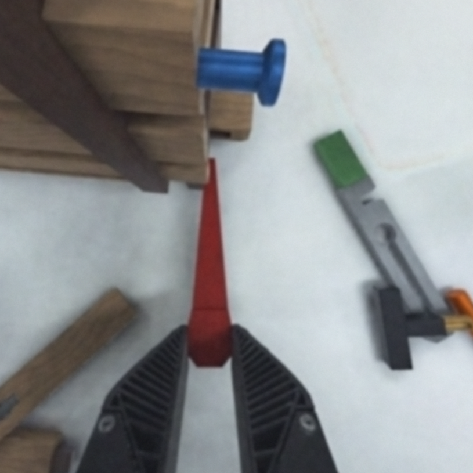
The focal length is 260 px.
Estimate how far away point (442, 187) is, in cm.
17.6
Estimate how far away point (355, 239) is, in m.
0.17
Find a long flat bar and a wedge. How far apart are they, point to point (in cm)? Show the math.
Long flat bar: pixel (341, 161), depth ≈ 16.7 cm
Wedge: pixel (206, 336), depth ≈ 12.5 cm
Offset across the image ≈ 12.4 cm
Depth offset = 16.7 - 12.5 = 4.2 cm
Distance = √(offset across the image² + depth offset²) = √(12.4² + 4.2²) = 13.1 cm
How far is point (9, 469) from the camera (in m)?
0.14
